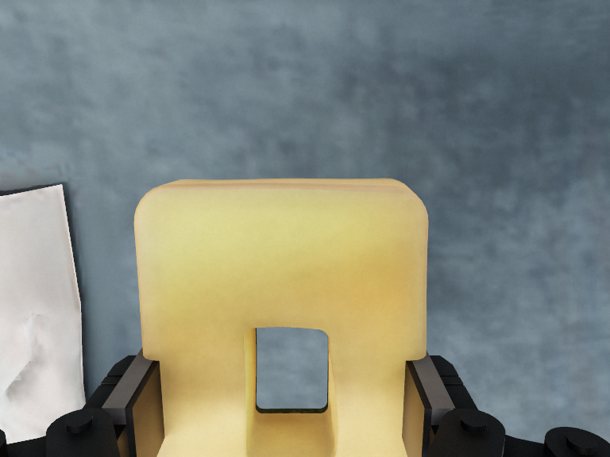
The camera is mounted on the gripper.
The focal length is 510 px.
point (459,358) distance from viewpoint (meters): 0.25
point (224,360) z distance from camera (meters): 0.13
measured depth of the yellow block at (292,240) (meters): 0.12
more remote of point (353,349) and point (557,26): point (557,26)
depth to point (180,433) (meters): 0.13
